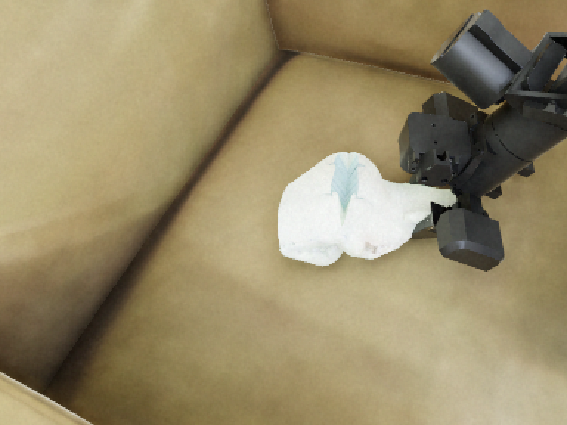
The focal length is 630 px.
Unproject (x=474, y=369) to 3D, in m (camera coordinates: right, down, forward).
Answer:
(0.177, 0.146, 0.576)

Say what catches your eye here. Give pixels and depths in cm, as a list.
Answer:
- white cloth [369, 225]: 61.2 cm

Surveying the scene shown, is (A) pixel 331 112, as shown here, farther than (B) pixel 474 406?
Yes

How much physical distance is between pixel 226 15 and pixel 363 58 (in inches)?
8.15

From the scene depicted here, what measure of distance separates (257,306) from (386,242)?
15.0cm

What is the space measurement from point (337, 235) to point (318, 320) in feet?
0.315

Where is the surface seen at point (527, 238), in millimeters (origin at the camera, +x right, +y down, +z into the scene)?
(250, 27, 633)

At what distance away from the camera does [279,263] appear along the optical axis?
68.0 cm

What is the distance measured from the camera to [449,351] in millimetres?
588

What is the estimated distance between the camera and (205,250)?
2.345 ft

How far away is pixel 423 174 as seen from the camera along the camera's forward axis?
0.537 metres

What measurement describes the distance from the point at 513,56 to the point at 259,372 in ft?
1.229

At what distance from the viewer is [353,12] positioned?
79.2cm

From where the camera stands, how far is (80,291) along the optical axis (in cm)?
68.7

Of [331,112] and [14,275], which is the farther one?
[331,112]

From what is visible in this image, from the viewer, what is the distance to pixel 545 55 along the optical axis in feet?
1.598

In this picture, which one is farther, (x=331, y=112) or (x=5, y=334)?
(x=331, y=112)

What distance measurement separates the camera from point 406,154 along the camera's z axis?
0.554 metres
